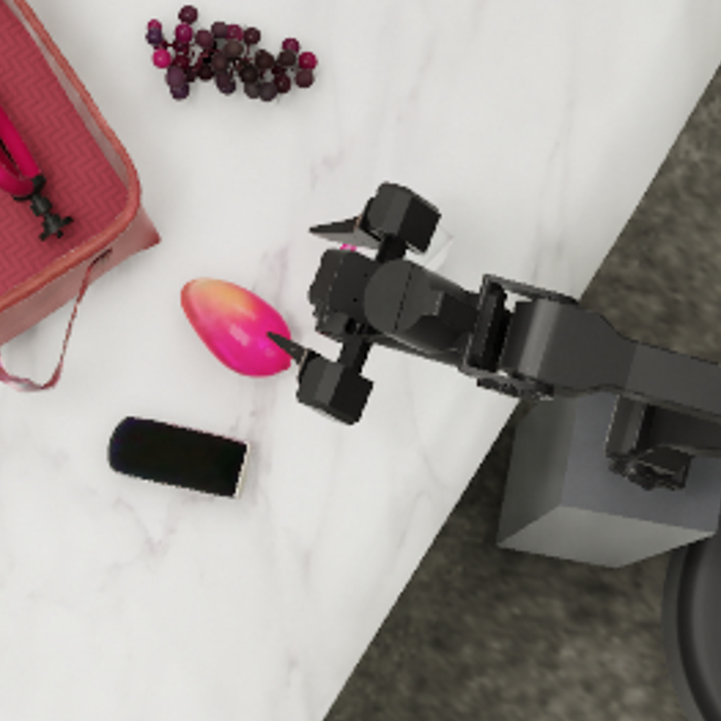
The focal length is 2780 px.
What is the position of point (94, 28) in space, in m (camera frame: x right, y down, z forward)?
(-0.239, -0.298, 2.502)

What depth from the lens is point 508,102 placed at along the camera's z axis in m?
2.506

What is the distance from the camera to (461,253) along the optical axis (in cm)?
248.8

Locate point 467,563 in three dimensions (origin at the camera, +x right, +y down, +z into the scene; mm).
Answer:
(122, 232, 3176)

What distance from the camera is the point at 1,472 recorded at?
96.55 inches

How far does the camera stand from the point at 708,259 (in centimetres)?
322.6

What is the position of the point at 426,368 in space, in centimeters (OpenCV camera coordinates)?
(5.8, 0.7, 247.5)

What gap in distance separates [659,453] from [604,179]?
30.3cm

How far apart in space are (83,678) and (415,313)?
588mm

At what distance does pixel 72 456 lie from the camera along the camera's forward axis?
8.058ft

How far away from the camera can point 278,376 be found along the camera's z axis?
2470 millimetres

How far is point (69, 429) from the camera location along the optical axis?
2459 millimetres

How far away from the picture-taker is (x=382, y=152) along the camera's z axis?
2497mm

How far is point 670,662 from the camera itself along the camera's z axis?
3.064 m
